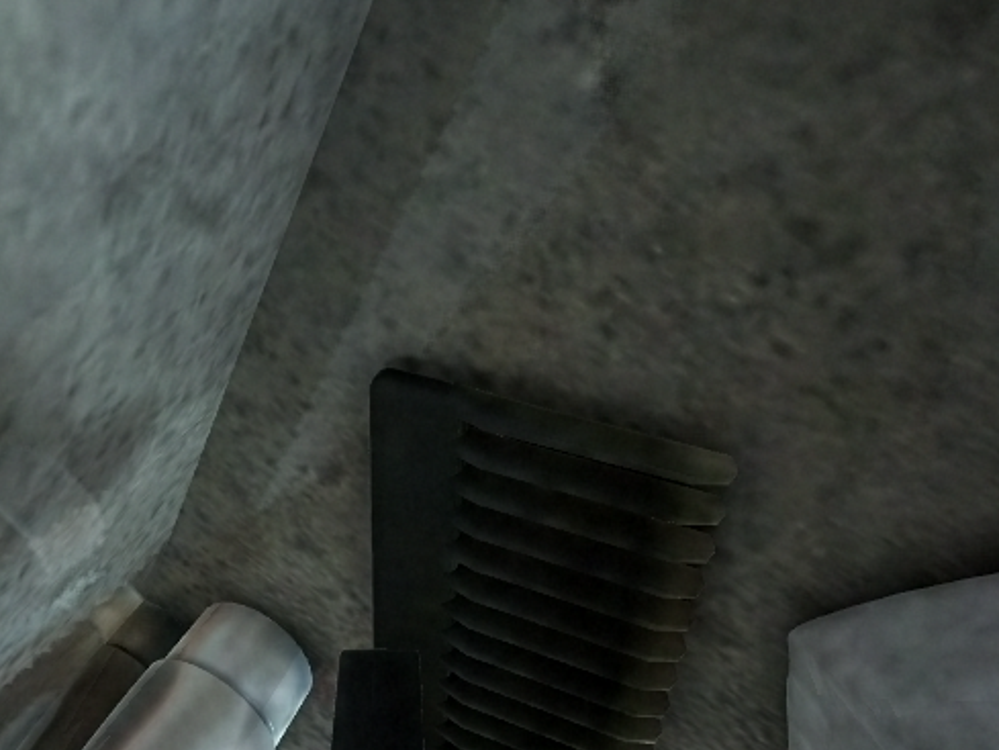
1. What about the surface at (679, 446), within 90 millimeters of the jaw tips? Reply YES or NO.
YES
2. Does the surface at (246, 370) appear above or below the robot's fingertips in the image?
above
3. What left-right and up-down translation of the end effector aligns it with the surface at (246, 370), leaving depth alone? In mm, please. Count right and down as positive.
[-28, -22]
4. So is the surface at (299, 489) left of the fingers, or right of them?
left
